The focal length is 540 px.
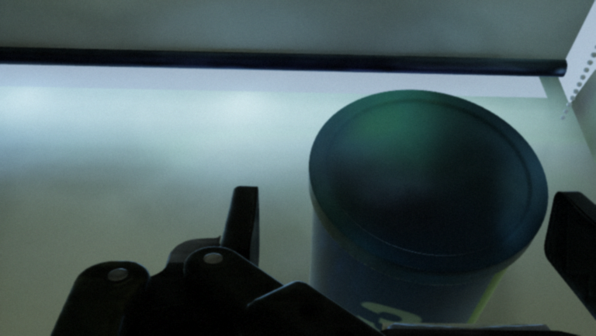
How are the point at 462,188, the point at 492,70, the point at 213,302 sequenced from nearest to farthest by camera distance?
1. the point at 213,302
2. the point at 462,188
3. the point at 492,70

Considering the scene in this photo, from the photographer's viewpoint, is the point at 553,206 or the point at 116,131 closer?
the point at 553,206

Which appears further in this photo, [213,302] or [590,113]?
[590,113]

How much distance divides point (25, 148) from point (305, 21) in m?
0.266

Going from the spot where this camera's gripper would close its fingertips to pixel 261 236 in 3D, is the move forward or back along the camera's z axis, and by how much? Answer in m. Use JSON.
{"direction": "forward", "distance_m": 0.243}

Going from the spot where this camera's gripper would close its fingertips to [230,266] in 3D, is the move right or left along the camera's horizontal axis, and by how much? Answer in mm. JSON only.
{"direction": "left", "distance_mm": 45}

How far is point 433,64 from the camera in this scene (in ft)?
1.571

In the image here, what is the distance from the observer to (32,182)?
0.448 meters

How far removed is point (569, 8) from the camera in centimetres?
44.2

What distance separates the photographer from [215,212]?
0.430m

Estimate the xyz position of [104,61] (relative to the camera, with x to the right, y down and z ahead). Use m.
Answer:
(-0.172, -0.095, 0.483)

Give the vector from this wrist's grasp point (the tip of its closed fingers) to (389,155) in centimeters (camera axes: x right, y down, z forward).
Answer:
(0.0, -1.5, 1.5)

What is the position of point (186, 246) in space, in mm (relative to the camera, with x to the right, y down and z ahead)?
(-26, 19, 128)

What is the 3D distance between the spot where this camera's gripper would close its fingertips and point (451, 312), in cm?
4.5

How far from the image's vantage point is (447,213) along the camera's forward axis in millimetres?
172

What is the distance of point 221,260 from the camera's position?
11.3 centimetres

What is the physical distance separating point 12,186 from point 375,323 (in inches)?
14.33

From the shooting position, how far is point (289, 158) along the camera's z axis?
0.468m

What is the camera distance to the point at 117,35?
1.549 ft

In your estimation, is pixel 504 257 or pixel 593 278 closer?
pixel 593 278

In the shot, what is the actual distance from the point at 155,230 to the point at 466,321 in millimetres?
279

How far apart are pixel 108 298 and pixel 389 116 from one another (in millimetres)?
129

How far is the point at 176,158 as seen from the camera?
467mm

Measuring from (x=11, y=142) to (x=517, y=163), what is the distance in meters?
0.438

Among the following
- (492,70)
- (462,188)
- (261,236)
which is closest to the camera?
(462,188)

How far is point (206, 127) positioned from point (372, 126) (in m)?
0.315

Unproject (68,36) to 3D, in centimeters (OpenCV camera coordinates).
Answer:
(-20.0, -11.5, 47.4)
